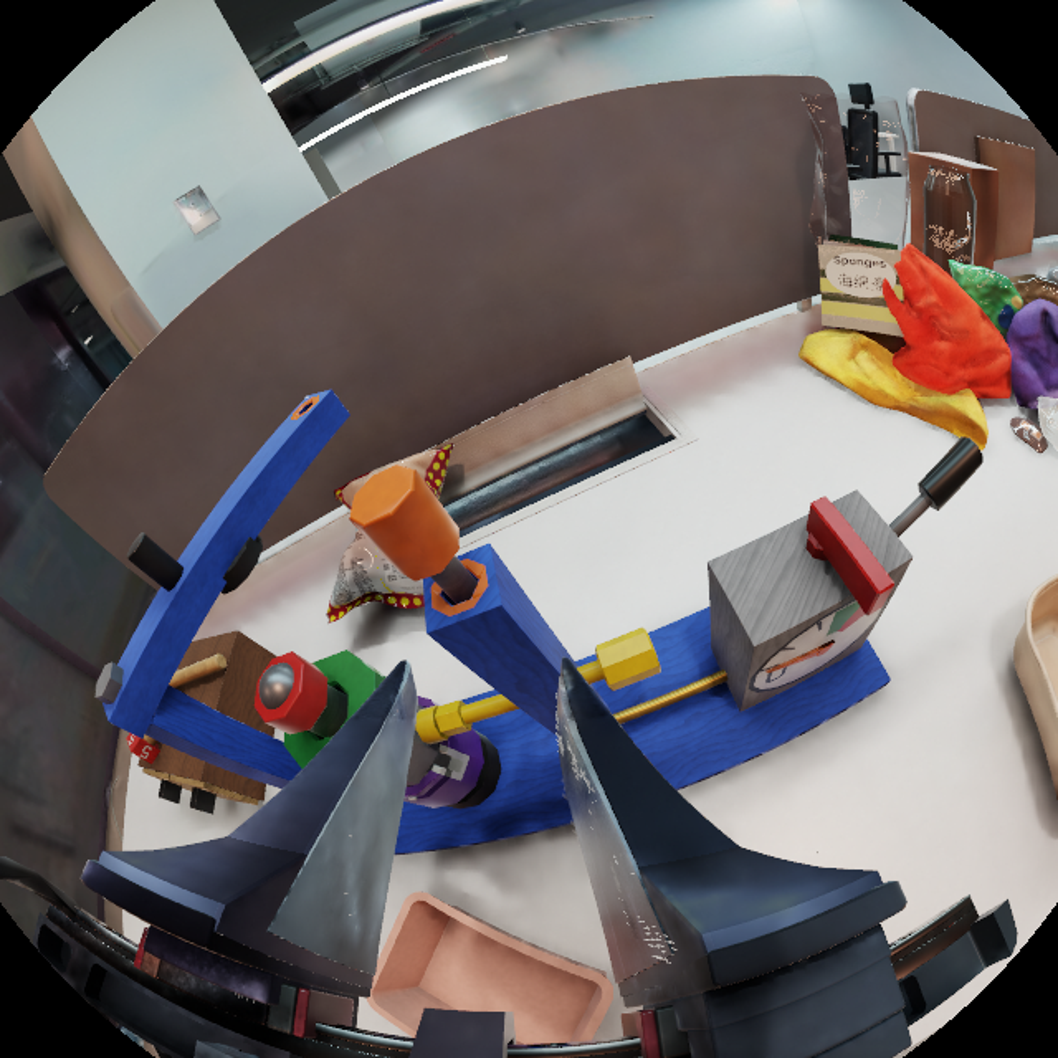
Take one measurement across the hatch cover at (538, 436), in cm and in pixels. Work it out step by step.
True span ≈ 7.1 cm
Edge pixels: (522, 403), (548, 457)
Span in pixels = √((548 − 522)² + (457 − 403)²) = 60 px
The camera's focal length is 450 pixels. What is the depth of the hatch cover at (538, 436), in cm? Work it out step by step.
Depth = focal length × true span ÷ span in pixels = 450 × 7.1 ÷ 60 = 53.2 cm
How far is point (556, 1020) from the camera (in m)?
0.155
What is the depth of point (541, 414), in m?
0.490
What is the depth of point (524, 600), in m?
0.163
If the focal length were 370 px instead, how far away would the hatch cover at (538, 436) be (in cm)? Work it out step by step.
Depth = focal length × true span ÷ span in pixels = 370 × 7.1 ÷ 60 = 43.8 cm
